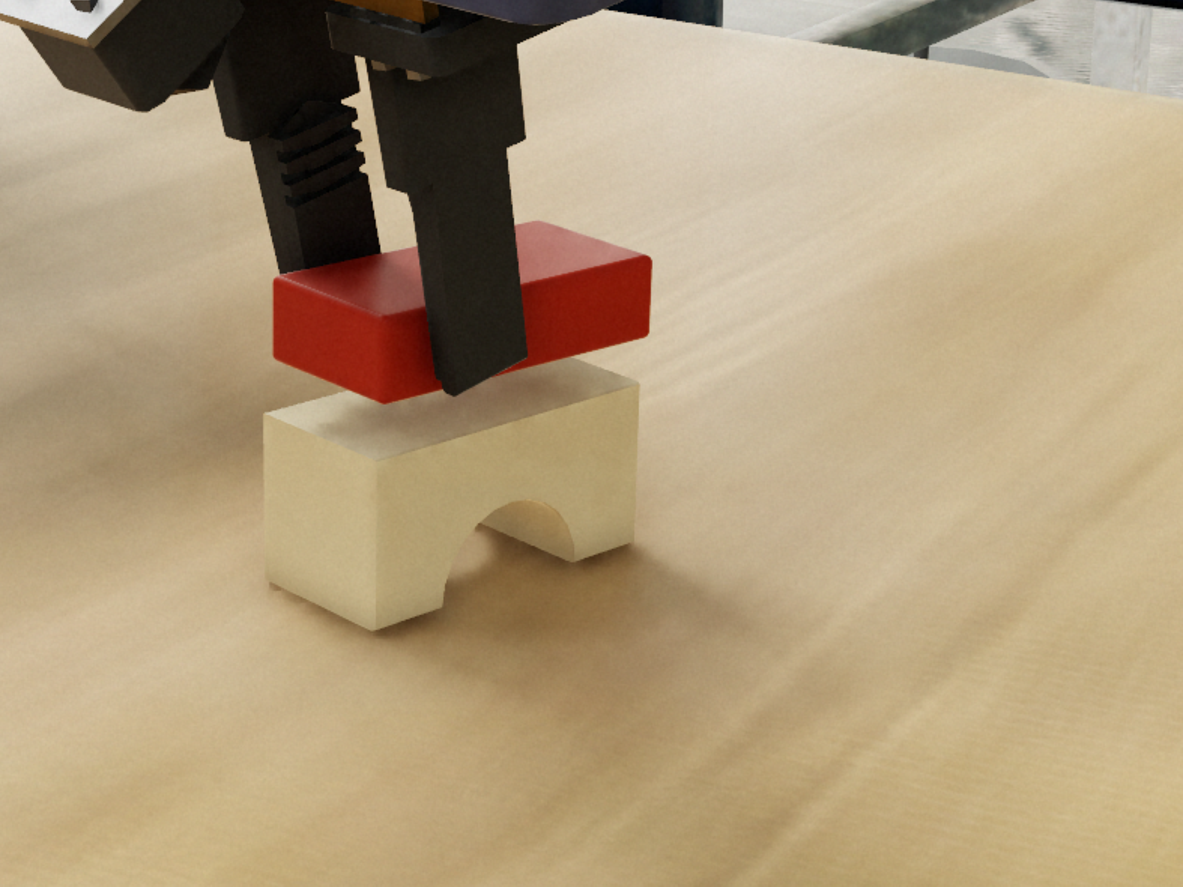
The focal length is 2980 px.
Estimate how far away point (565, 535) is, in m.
0.517
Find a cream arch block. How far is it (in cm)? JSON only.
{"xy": [372, 528], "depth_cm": 48.3}
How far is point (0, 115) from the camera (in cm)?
80.2
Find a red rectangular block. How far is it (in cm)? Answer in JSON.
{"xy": [360, 349], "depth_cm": 47.9}
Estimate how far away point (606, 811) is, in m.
0.432
